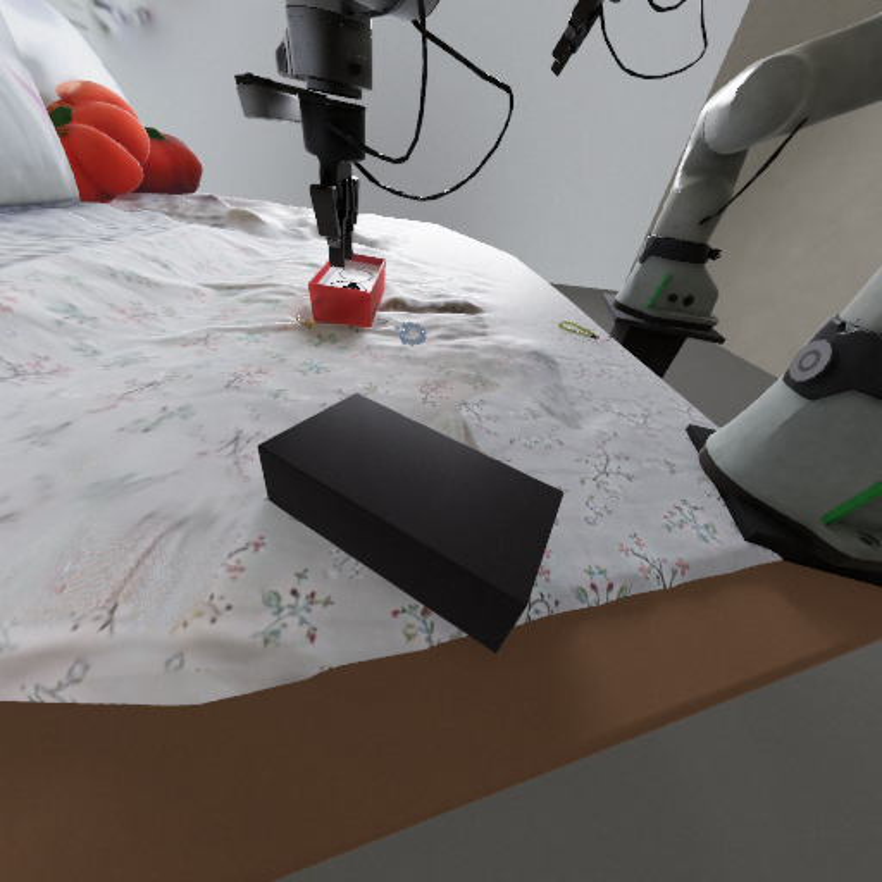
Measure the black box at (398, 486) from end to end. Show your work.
Real span ≈ 18.2 cm
Opposite edges: (303, 422), (535, 577)
Apparent span = √((535 − 303)² + (577 − 422)²) = 279 px
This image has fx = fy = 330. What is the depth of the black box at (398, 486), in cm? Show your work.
Distance from the camera = focal length × real span / apparent span = 330 × 18.2 / 279 = 21.5 cm
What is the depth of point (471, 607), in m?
0.178
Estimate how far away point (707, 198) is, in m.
0.619
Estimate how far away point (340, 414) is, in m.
0.252
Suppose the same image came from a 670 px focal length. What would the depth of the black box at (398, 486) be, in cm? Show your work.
Distance from the camera = focal length × real span / apparent span = 670 × 18.2 / 279 = 43.7 cm
